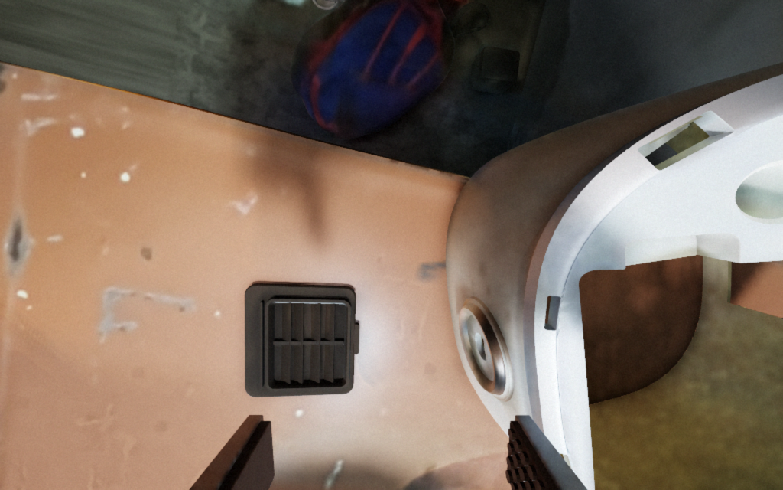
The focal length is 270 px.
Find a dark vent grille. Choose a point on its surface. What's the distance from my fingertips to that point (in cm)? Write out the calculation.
Where the fingertips would meet: at (389, 419), depth ≈ 9.8 cm
Dark vent grille: at (311, 328), depth ≈ 18.5 cm
Forward = object depth − fingertip depth = 18.5 − 9.8 = 8.7 cm
Right of the fingertips ≈ -5.4 cm
Down from the fingertips ≈ -0.6 cm
Total distance = √(forward² + right² + down²) = √(8.7² + (-5.4)² + (-0.6)²) = 10.3 cm
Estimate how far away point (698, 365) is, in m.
0.215
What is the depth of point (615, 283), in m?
0.212
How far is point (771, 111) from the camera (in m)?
0.068
